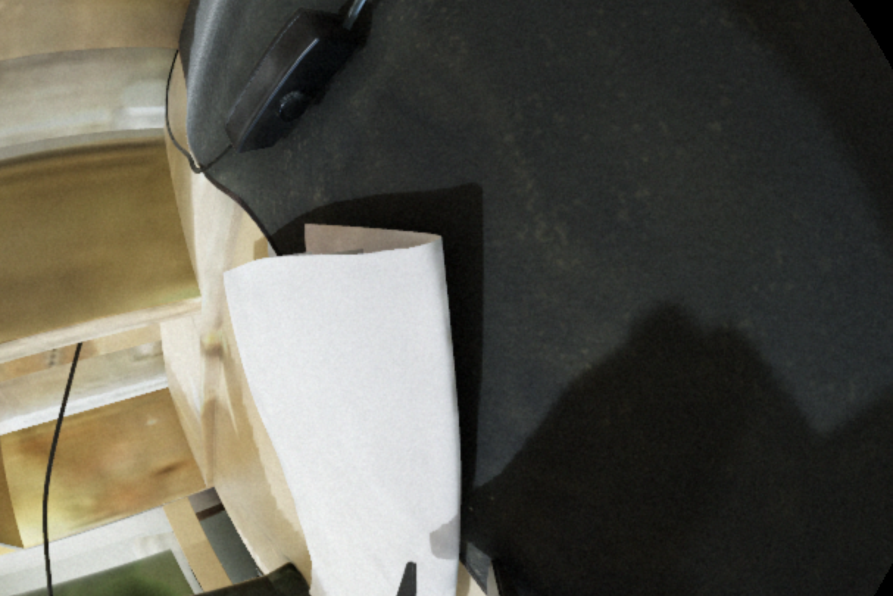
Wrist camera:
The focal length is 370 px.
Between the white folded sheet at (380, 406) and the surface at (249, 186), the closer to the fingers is the white folded sheet.
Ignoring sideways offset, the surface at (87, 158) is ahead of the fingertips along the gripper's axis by 15 centimeters.
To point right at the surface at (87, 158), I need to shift 31 centimeters left and 20 centimeters up.
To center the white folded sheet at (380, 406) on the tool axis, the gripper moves 2 centimeters left and 6 centimeters up.
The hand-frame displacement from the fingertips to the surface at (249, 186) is 8 centimeters left, 13 centimeters up and 6 centimeters forward.
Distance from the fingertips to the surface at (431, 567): 1 centimeter.
